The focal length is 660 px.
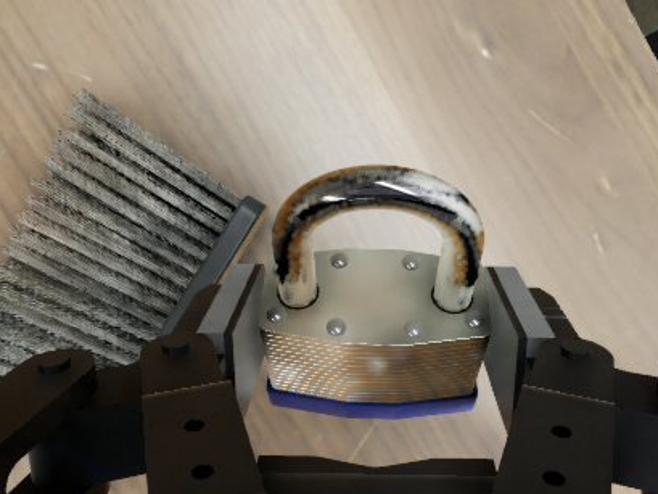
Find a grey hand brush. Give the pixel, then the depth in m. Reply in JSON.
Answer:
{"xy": [131, 264], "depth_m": 0.246}

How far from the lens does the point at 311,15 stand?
0.263 meters

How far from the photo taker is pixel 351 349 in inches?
5.50

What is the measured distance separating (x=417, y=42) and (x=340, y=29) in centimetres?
3.2

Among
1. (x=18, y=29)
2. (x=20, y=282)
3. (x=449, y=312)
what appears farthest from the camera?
(x=18, y=29)

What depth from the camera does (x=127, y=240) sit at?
0.247 m

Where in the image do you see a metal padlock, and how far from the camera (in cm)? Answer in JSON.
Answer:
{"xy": [353, 353], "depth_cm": 14.1}

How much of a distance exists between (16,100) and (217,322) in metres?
0.183

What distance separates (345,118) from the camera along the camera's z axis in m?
0.265

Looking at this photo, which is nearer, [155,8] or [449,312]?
[449,312]

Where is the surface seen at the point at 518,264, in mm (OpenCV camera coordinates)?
(79, 7, 271)

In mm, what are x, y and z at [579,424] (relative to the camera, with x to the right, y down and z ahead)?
(31, 22, 83)

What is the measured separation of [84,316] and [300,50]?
0.131 metres

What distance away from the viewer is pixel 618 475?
0.351 ft

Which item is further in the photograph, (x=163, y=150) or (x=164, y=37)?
(x=164, y=37)

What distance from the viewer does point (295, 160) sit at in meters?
0.265

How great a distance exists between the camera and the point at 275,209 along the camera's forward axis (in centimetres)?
26.6

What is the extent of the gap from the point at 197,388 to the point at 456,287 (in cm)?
6.2

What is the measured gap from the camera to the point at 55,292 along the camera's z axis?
23.7 cm
